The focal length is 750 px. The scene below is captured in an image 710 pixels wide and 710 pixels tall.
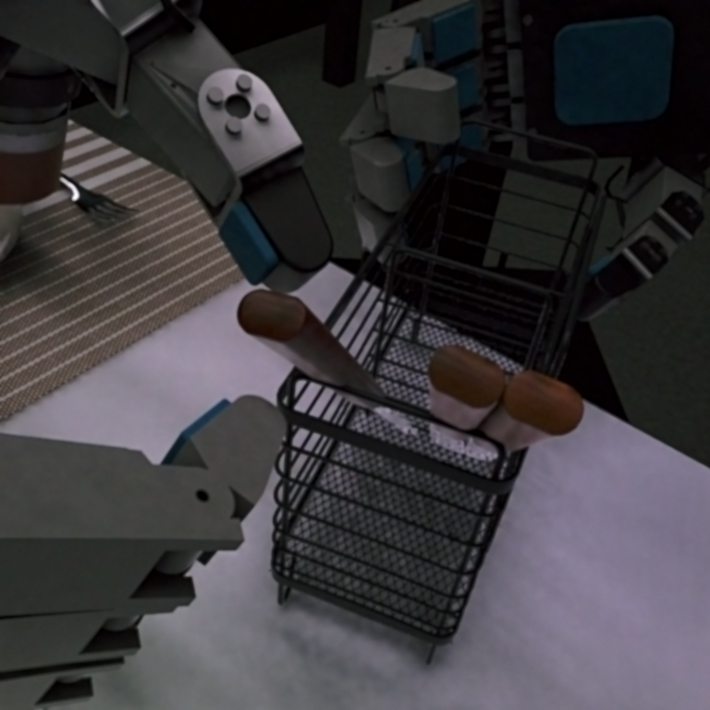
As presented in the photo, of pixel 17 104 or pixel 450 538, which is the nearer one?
pixel 450 538

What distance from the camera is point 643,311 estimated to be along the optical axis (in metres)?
1.689

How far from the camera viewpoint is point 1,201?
403 mm

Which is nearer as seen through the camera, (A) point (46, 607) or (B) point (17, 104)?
(A) point (46, 607)

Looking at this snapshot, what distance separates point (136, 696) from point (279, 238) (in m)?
0.205

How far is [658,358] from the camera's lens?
1.572 metres

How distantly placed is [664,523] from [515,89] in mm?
245

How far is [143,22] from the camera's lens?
0.170 metres

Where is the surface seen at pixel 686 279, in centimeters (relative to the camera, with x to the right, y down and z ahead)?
(79.5, -18.1, 179.8)

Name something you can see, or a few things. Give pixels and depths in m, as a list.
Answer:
- black wire utensil holder [455, 472]: 0.223 m
- brown handled knife [276, 312]: 0.170 m

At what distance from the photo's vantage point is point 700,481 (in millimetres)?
399

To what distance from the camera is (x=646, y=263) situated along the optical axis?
0.365 meters

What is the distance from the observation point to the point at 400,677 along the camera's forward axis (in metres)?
0.306

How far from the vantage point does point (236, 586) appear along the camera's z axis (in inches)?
12.95

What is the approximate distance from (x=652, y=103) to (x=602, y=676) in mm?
282

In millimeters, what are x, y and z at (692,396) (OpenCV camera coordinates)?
(674, 82, 1495)

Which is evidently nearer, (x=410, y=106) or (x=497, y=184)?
(x=410, y=106)

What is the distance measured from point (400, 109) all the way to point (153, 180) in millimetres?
291
